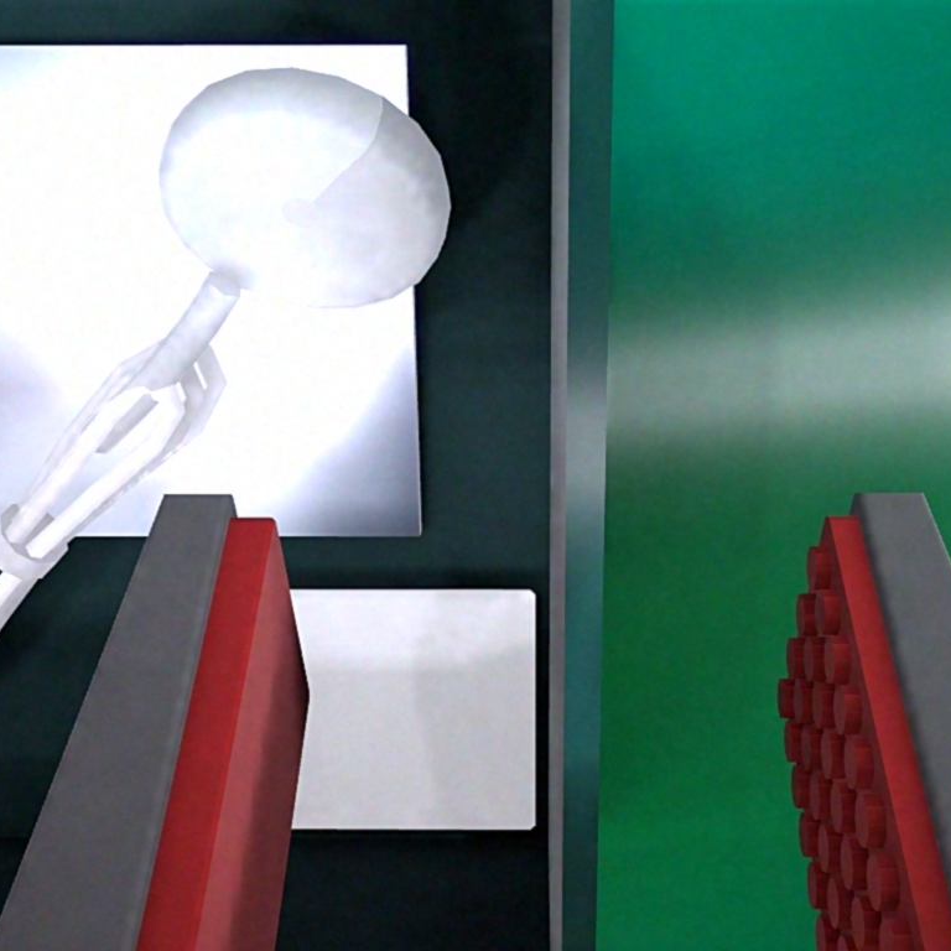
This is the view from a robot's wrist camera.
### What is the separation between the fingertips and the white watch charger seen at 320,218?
50 mm

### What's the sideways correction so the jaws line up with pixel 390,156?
Left: 13 mm

